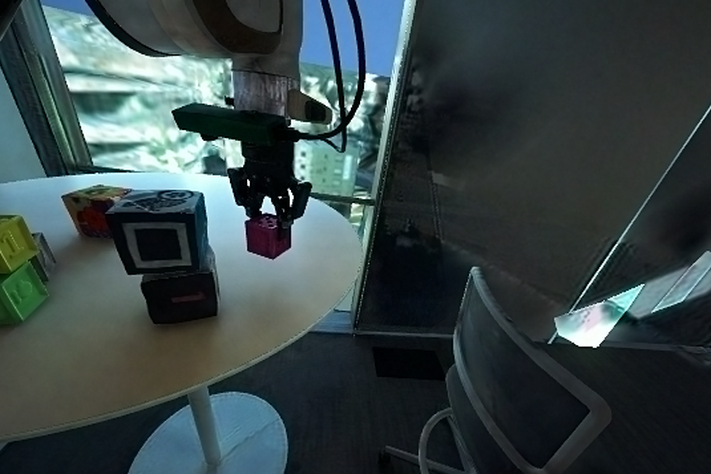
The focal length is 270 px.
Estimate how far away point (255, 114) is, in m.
0.293
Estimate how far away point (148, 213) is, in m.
0.289
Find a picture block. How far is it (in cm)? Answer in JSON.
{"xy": [178, 217], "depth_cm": 29.9}
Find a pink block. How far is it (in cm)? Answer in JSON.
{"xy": [259, 237], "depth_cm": 44.0}
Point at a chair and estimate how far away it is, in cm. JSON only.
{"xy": [509, 428], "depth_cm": 60.3}
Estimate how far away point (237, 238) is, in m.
0.599
